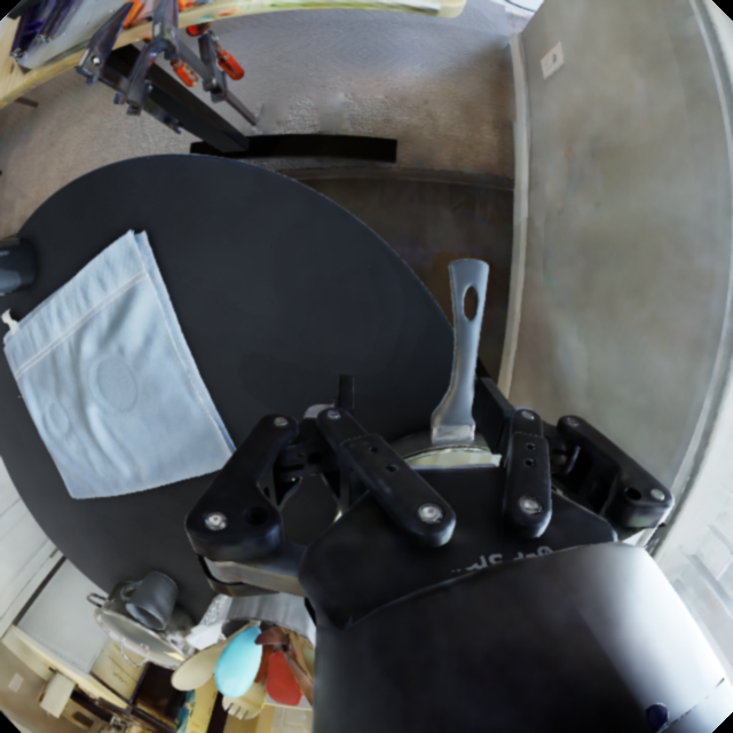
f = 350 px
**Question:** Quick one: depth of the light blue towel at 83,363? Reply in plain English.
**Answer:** 381 millimetres, roughly.

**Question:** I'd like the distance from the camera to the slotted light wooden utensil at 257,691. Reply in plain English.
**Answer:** 333 millimetres.

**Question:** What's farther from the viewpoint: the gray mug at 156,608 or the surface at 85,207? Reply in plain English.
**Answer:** The gray mug at 156,608 is further.

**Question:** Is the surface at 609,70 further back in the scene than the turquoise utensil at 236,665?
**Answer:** yes

